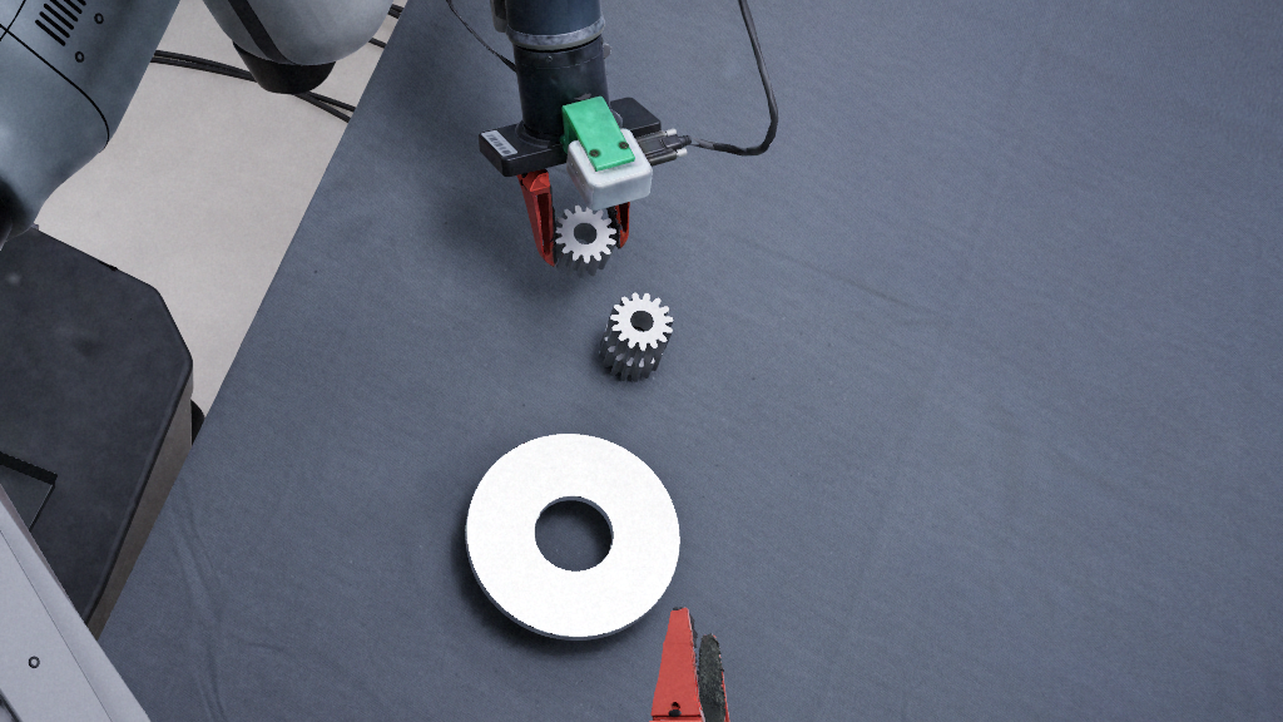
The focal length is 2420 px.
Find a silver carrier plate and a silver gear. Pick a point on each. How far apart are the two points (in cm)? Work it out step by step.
Silver carrier plate: at (493, 542), depth ≈ 153.2 cm
Silver gear: at (579, 219), depth ≈ 159.2 cm
Difference across the image ≈ 21.4 cm
Depth difference = 159.2 - 153.2 = 6.0 cm
Straight-line distance = sqrt(difference across the image^2 + depth difference^2) = sqrt(21.4^2 + 6.0^2) = 22.2 cm
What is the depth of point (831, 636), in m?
1.580
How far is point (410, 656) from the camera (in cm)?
152.9
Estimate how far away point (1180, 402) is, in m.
1.691
